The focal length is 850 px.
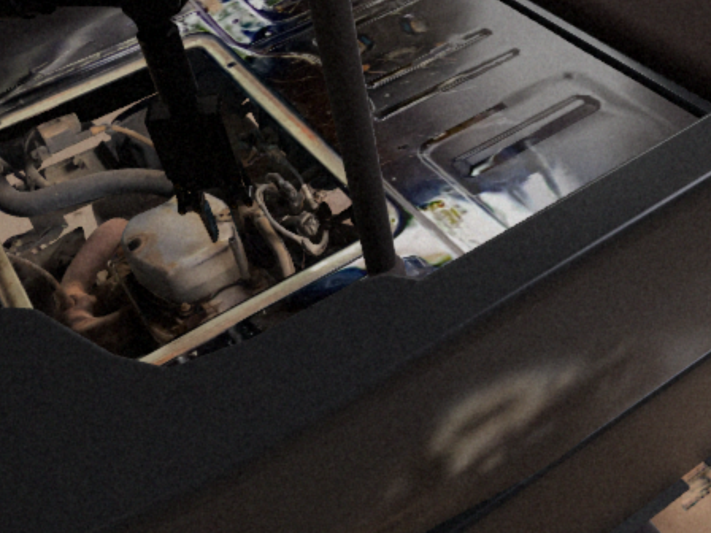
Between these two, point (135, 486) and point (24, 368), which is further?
point (24, 368)

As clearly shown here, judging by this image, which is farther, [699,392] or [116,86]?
[116,86]

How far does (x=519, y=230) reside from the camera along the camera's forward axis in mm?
654

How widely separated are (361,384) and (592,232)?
0.707 feet

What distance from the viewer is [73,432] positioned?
0.586m

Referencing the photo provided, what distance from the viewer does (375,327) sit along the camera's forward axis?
1.998 ft

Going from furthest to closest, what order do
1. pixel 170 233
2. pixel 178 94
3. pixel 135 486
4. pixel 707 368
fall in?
pixel 170 233 → pixel 178 94 → pixel 707 368 → pixel 135 486

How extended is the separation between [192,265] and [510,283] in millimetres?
691

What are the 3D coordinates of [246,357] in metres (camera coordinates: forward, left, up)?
(0.608, 0.077, -0.064)

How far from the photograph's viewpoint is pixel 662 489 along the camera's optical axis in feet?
3.587

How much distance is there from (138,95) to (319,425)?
149.2 centimetres

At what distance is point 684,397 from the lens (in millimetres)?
946

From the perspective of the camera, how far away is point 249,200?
113.1 centimetres

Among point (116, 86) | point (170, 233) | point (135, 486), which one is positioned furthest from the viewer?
point (116, 86)

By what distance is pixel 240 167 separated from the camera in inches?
44.02

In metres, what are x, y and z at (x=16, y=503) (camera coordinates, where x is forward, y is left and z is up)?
(0.554, 0.215, -0.151)

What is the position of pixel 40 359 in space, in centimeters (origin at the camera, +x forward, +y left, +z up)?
(63.6, 23.0, -6.8)

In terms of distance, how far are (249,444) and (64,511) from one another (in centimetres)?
12.1

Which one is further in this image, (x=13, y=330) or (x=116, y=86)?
(x=116, y=86)

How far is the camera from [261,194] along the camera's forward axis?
4.107 feet

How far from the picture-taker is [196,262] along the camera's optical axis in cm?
122.0

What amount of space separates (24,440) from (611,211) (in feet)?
1.493

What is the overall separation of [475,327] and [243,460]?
7.26 inches
